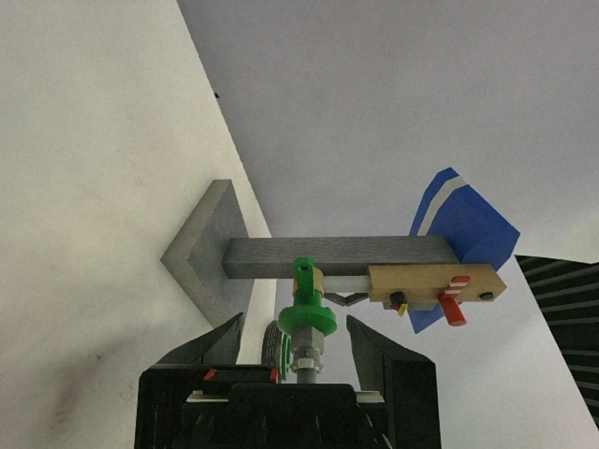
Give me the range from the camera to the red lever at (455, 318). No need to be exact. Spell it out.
Eight inches.

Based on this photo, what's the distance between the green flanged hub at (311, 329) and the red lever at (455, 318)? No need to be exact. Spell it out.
Six inches.

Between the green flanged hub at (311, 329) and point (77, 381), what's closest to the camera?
Point (77, 381).

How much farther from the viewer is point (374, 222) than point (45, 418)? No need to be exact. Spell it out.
Twenty-two inches.

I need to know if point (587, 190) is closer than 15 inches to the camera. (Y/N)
N.

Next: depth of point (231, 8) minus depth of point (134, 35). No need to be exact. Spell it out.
Three inches.

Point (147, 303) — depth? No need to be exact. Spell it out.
Seven inches.

